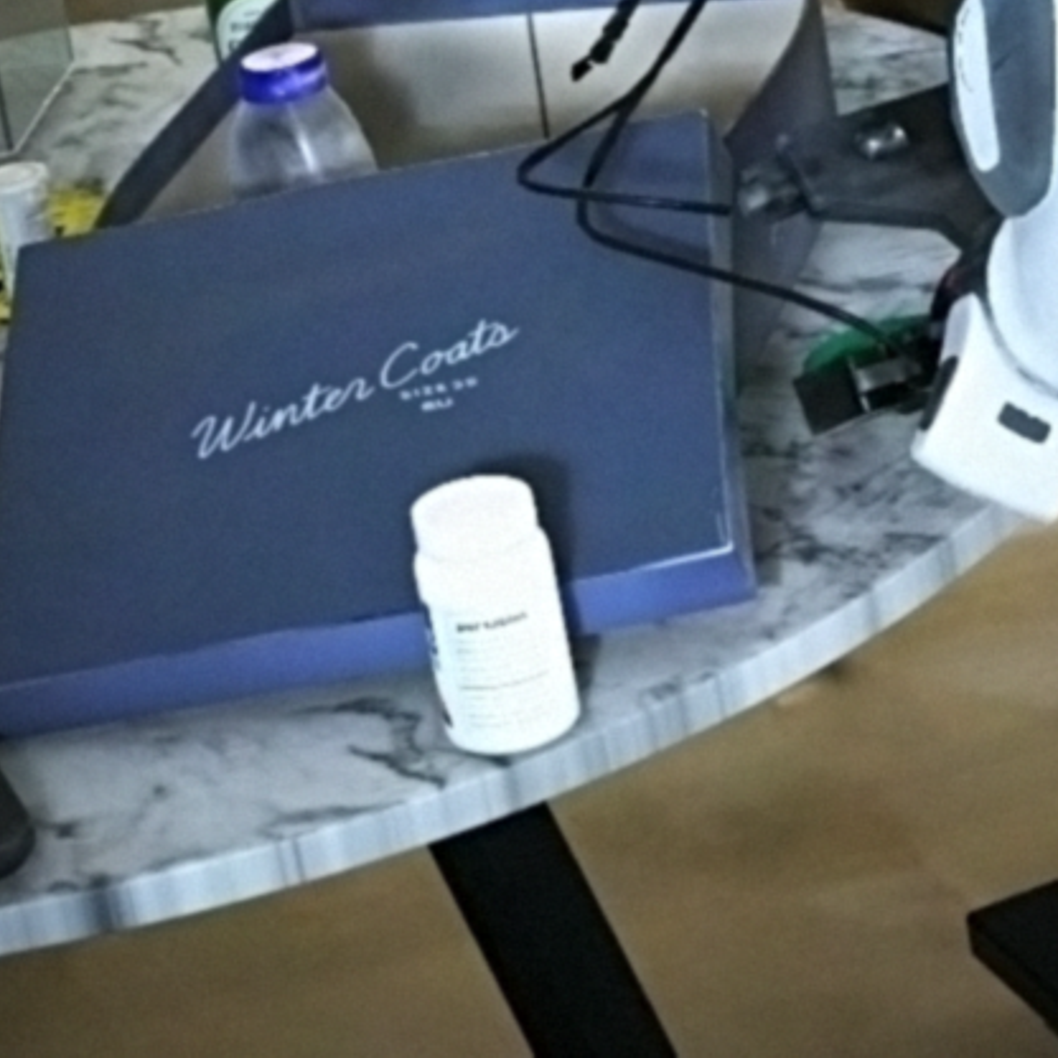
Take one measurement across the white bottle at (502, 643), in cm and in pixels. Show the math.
Real span ≈ 5.1 cm
Endpoints: (432, 656), (564, 632)
Span in the image = √((564 − 432)² + (656 − 632)²) = 134 px
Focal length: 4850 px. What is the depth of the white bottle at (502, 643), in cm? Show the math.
Depth = focal length × real span / span in the image = 4850 × 5.1 / 134 = 184.6 cm
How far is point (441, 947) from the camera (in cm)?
324.1
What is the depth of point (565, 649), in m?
1.852
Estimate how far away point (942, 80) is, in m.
2.468
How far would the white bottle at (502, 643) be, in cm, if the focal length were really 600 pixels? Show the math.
Depth = focal length × real span / span in the image = 600 × 5.1 / 134 = 22.8 cm
